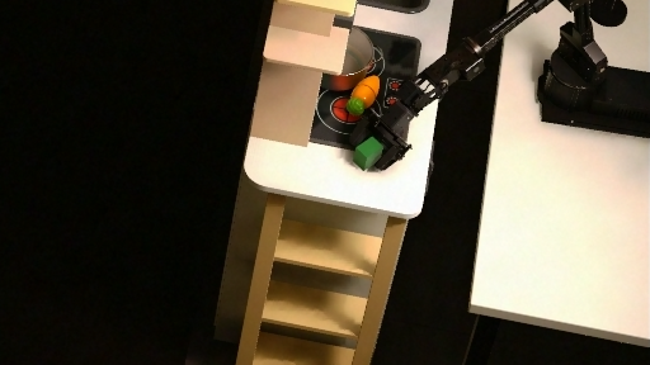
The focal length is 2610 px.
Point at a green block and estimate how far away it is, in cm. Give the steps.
Location: (363, 159)
Endpoints: (356, 164), (378, 142)
Span in the image = √((378 − 356)² + (164 − 142)²) = 31 px
Physical span ≈ 5.3 cm
Depth = focal length × physical span ÷ span in the image = 2610 × 5.3 ÷ 31 = 446.2 cm
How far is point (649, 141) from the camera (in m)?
4.51
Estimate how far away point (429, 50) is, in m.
4.41
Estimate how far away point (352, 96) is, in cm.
427.4
